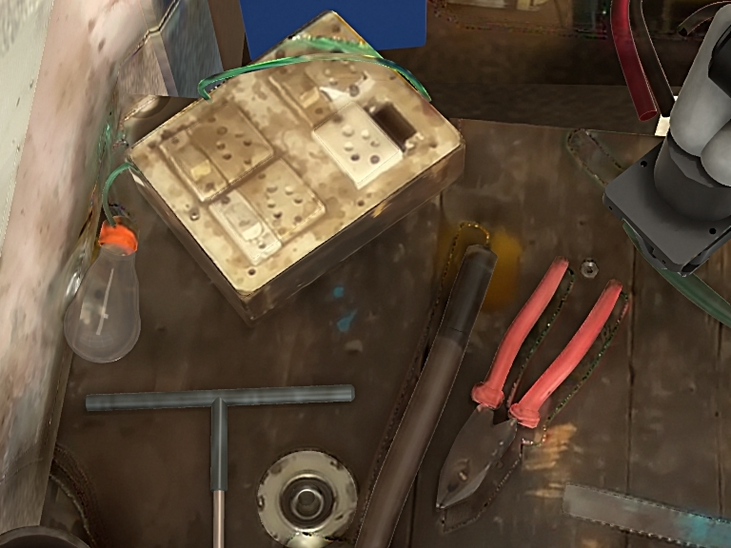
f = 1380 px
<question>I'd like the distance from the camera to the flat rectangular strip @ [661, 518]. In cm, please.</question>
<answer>86.7</answer>
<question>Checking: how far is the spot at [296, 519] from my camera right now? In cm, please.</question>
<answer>86.6</answer>
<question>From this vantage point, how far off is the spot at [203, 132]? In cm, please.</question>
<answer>92.0</answer>
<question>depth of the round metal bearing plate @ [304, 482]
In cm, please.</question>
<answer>87.3</answer>
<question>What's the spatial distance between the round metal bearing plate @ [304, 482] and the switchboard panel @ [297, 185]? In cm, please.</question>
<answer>19.3</answer>
